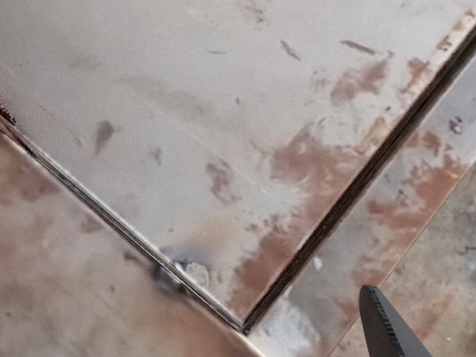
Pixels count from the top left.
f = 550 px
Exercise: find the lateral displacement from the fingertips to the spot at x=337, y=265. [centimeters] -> 8.1 centimeters to the right, approximately.
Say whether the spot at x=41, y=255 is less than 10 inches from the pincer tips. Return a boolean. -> true
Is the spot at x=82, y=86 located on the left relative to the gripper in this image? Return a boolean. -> true
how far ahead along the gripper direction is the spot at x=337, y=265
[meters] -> 0.088 meters ahead.
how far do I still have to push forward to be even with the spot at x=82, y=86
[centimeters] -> The spot at x=82, y=86 is 16.1 centimeters ahead.
